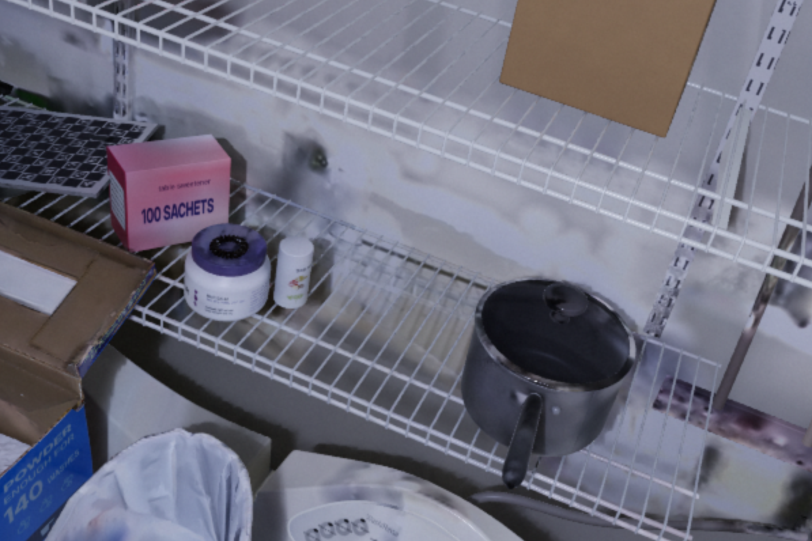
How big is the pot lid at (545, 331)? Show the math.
True size ≈ 18.7 cm
Endpoints: (476, 308), (633, 361)
Apparent size = √((633 − 476)² + (361 − 308)²) = 166 px
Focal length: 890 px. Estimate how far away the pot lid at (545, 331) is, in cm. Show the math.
Distance from the camera = focal length × true size / apparent size = 890 × 18.7 / 166 = 100.3 cm
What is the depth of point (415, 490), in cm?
112.8
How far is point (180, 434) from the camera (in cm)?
100.1
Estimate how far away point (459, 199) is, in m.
1.234
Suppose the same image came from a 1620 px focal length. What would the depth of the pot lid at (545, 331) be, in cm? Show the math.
Distance from the camera = focal length × true size / apparent size = 1620 × 18.7 / 166 = 182.5 cm
